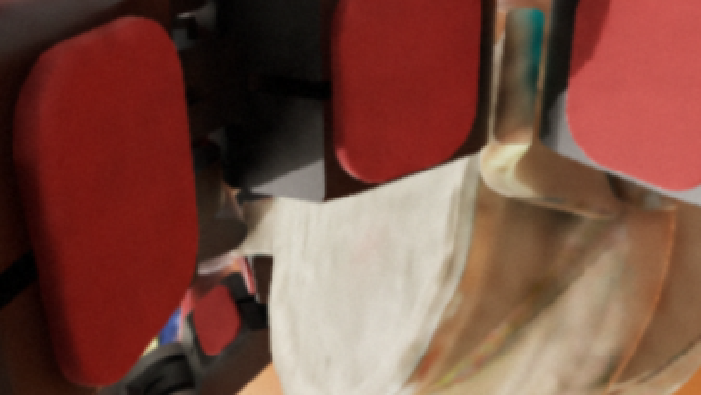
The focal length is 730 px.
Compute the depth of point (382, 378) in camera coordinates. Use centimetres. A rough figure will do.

19 cm

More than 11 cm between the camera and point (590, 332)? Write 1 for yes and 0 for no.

1

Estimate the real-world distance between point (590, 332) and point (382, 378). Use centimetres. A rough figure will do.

6 cm

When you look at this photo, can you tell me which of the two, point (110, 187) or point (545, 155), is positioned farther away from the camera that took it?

Point (545, 155)

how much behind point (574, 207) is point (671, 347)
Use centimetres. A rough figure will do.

5 cm

